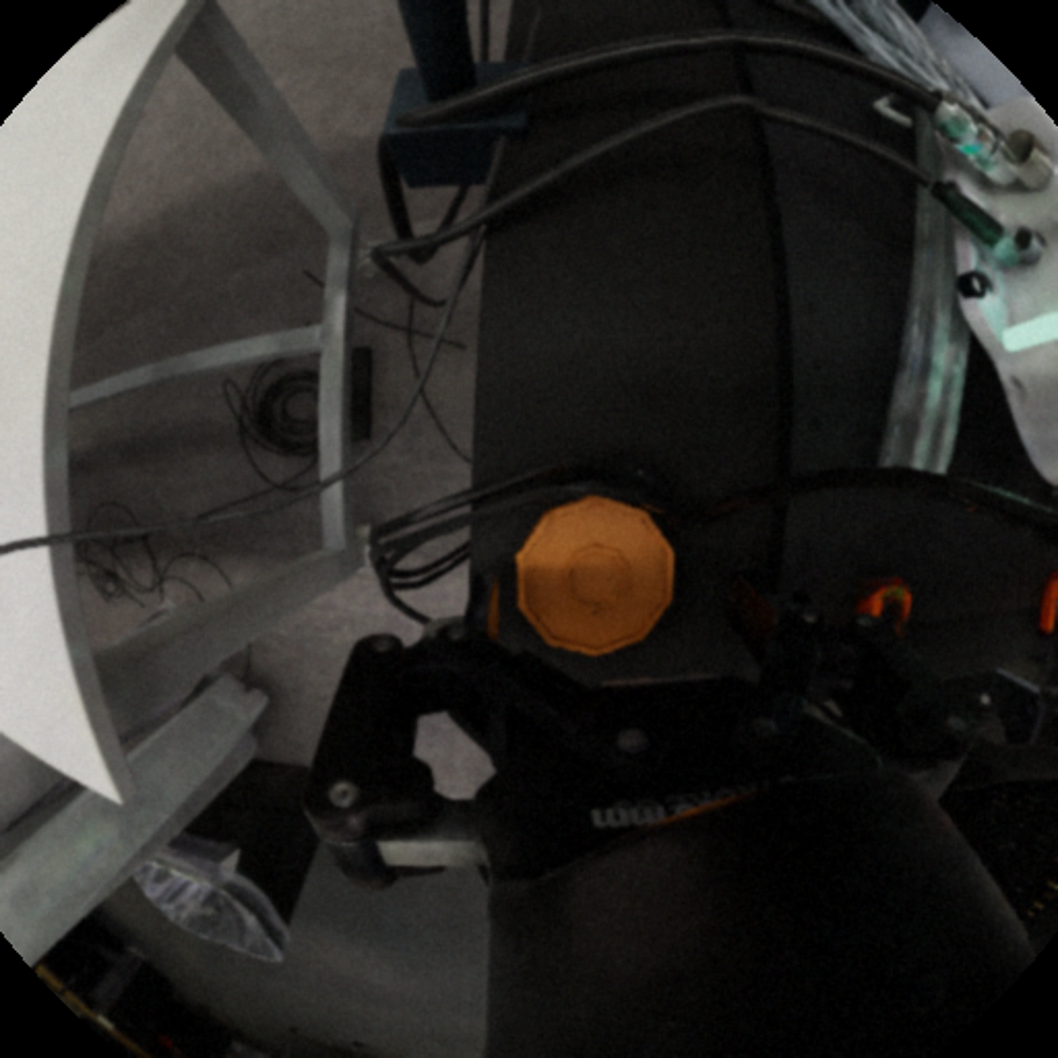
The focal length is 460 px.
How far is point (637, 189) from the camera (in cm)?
15.7
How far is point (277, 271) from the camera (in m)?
0.85
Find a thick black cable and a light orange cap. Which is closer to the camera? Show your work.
Thick black cable: at (457, 104), depth ≈ 13.0 cm
Light orange cap: at (616, 571), depth ≈ 17.3 cm
Depths: 13.0 < 17.3
Closer to the camera: thick black cable
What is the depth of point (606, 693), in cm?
9.4
